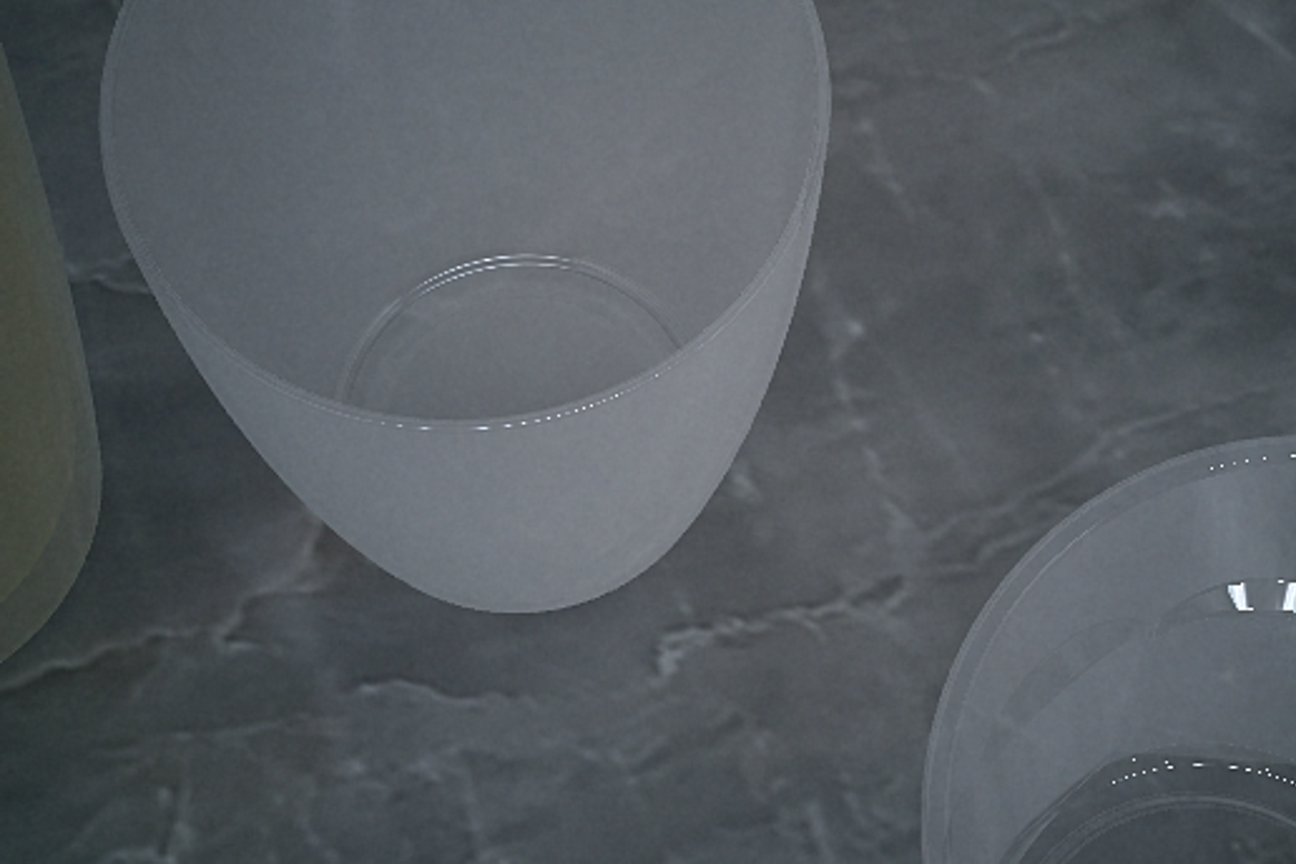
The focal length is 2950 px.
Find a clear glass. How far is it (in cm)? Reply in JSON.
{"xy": [483, 76], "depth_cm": 37.6}
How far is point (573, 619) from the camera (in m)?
0.392
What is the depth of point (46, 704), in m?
0.385
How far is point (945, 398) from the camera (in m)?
0.405
